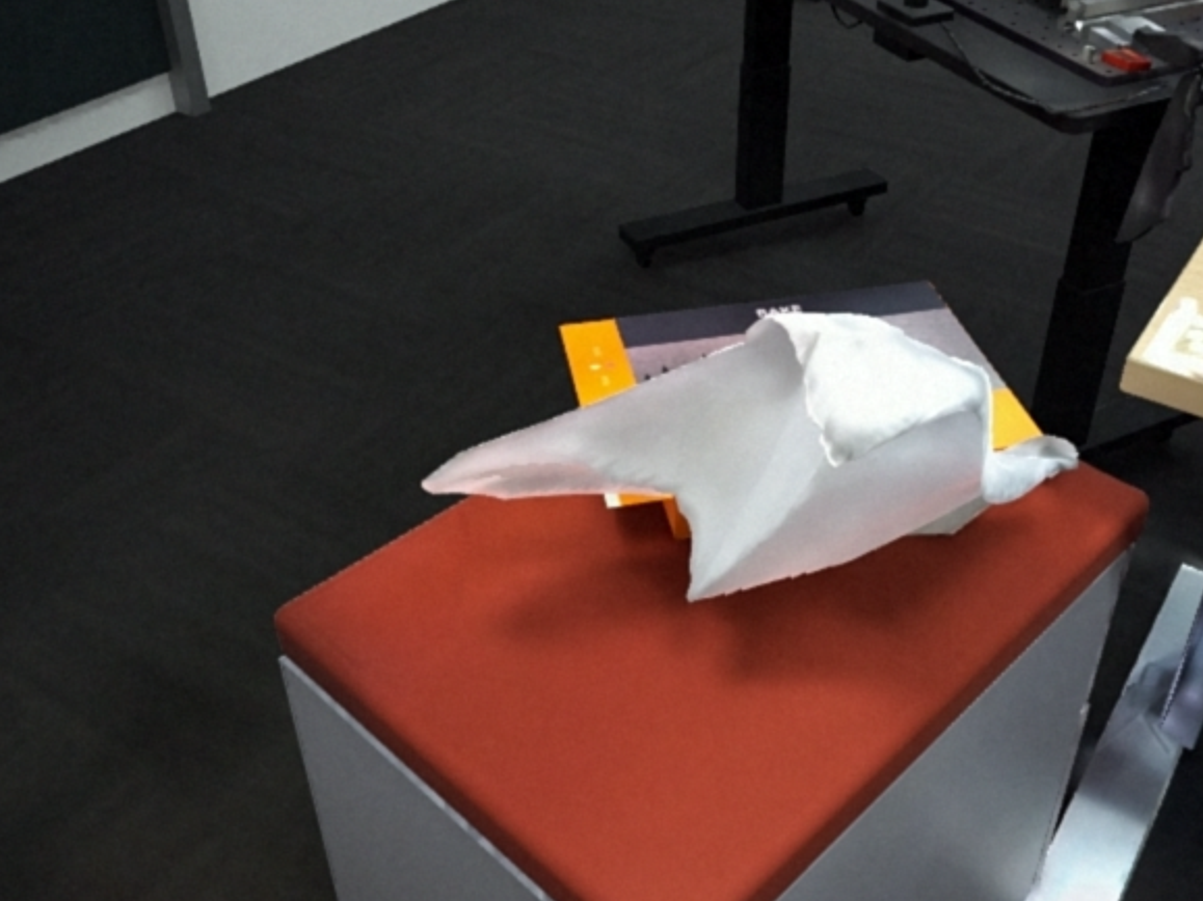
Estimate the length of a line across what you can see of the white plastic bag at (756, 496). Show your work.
True span: about 15.4 cm
Endpoints: (716, 351), (779, 579)
Apparent span = sqrt((779 - 716)^2 + (579 - 351)^2) = 237 px
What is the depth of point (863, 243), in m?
2.536
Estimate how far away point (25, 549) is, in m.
1.761
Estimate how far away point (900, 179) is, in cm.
277.3
